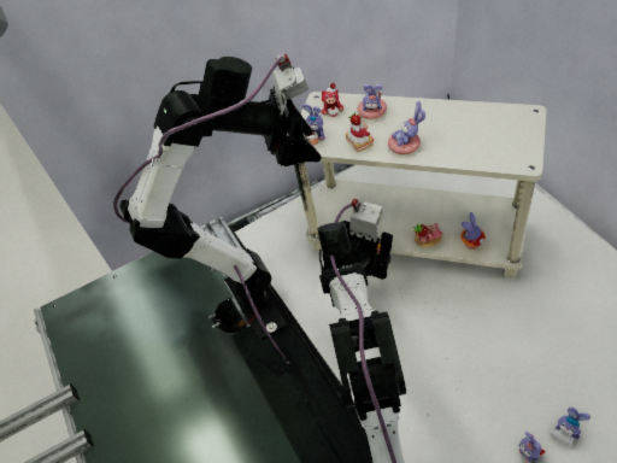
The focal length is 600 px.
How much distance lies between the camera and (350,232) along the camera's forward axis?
49.41 inches

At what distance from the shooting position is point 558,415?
116.4 centimetres

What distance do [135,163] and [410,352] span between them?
2.455 ft

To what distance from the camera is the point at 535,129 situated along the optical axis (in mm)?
1176

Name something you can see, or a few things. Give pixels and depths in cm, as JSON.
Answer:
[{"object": "pink animal toy", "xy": [425, 239], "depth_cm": 136.5}, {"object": "purple rabbit toy", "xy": [569, 421], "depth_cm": 110.6}]

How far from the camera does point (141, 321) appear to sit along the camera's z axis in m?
1.440

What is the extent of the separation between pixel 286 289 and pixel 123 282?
0.423 meters

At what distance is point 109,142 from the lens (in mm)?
1304

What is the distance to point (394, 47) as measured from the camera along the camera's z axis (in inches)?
59.63

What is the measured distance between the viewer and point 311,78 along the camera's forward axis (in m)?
1.454

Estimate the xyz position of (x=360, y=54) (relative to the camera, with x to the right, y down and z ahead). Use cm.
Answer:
(12.9, -43.5, 147.8)

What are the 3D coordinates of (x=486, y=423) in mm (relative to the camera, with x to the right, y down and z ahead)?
(348, 377, 1174)

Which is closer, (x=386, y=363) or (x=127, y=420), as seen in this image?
(x=386, y=363)

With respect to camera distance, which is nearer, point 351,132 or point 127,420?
point 351,132

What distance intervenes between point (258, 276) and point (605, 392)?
739 millimetres

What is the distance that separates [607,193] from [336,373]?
72.8 cm

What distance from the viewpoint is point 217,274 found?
4.918 feet
